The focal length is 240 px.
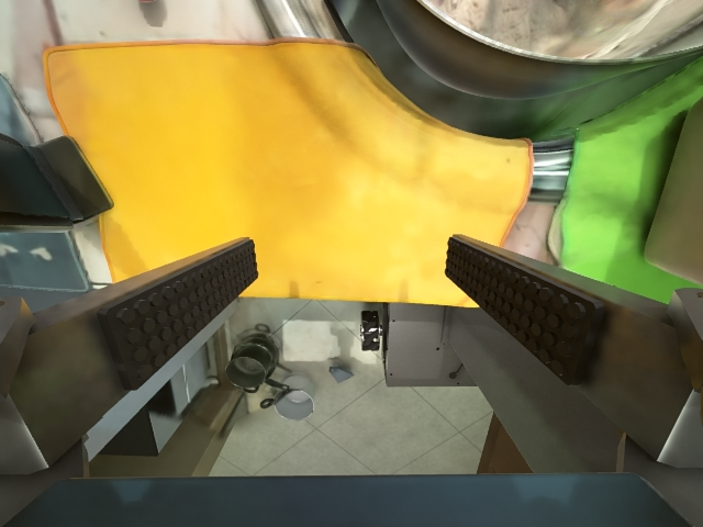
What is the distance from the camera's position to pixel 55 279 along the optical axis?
21.7 cm

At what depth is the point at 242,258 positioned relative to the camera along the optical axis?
0.104 m

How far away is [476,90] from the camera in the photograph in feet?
0.635

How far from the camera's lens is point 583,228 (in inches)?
7.96

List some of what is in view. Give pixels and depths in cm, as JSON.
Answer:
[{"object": "saucepan", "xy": [272, 349], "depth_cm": 117.9}, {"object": "large round metal container", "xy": [494, 70], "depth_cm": 15.3}, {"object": "dark cooking pot", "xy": [253, 372], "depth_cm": 119.1}, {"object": "black angular panel", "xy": [70, 187], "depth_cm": 19.1}, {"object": "dark flat slab", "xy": [48, 222], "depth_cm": 17.1}]

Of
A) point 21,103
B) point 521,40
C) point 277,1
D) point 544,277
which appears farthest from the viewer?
point 521,40

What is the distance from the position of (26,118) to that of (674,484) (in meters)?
0.356

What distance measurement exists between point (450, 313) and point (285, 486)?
0.876 meters

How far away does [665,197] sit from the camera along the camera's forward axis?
0.179m

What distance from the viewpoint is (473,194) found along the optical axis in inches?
7.44

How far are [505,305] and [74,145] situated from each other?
11.84 inches

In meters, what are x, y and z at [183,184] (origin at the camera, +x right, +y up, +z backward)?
(-0.137, 0.064, -0.193)

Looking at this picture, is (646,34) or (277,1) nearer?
(277,1)

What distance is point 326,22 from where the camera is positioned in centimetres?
16.3

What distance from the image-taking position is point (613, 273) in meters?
0.213

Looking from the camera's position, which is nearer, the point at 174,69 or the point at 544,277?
the point at 544,277

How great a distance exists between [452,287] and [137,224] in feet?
0.921

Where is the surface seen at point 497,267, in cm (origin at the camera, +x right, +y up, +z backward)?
(4.6, -0.1, -7.6)
